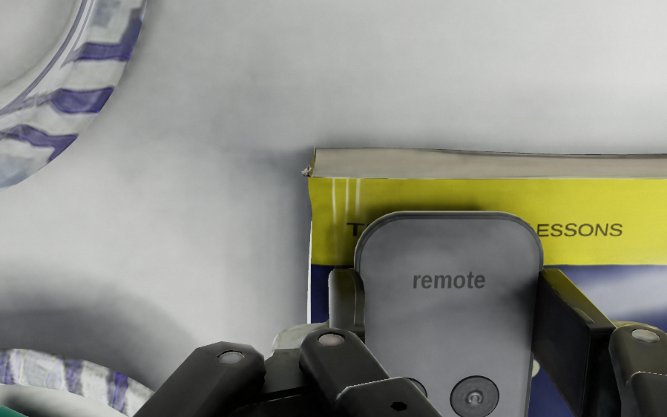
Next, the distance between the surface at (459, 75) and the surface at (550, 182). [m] approx 0.053 metres
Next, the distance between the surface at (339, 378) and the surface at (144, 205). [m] approx 0.127 metres
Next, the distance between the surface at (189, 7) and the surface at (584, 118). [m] approx 0.130 metres
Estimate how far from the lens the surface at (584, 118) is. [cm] It's about 21.2 centimetres away.
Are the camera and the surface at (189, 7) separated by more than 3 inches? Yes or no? Yes
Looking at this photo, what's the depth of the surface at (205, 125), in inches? I'd estimate 8.2 inches.
